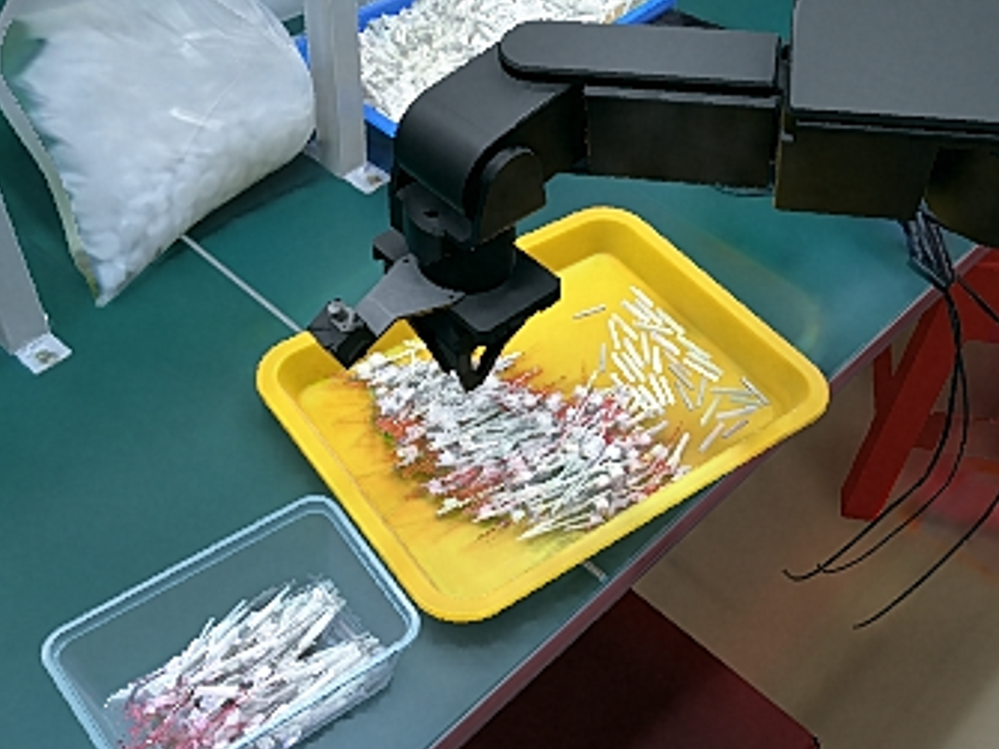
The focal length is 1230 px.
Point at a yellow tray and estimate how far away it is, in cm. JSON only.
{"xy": [603, 255], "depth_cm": 98.6}
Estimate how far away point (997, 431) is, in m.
1.595
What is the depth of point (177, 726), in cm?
67.5
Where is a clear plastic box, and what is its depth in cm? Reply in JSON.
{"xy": [308, 532], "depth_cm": 73.6}
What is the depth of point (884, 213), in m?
0.663
